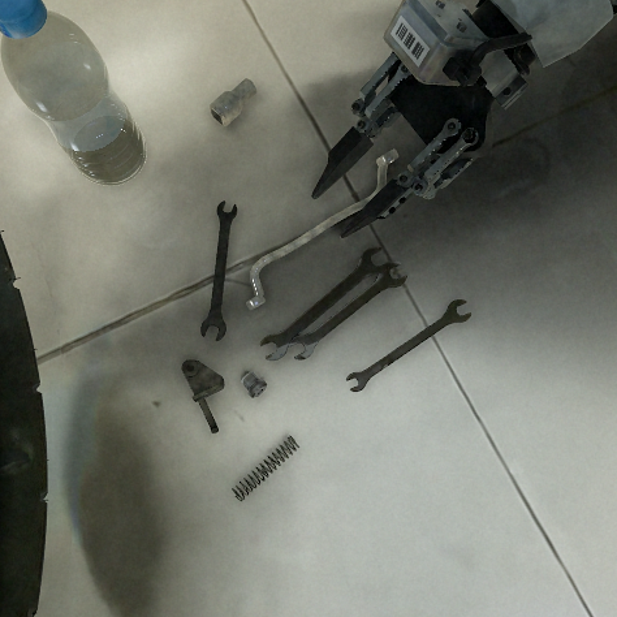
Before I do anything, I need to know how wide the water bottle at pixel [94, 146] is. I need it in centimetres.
5.4 centimeters.
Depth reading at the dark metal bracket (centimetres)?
43.6 centimeters.
